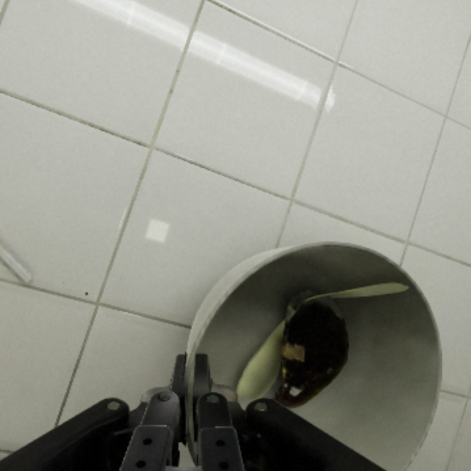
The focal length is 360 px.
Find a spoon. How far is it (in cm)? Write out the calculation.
Pixel: (255, 375)
Opposite edges: (248, 397), (284, 326)
Size in pixels = √((284 - 248)² + (397 - 326)²) = 80 px
True size ≈ 5.1 cm
Depth = focal length × true size / size in pixels = 360 × 5.1 / 80 = 22.9 cm
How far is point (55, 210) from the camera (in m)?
0.231
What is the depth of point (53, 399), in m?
0.235
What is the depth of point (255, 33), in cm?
26.0
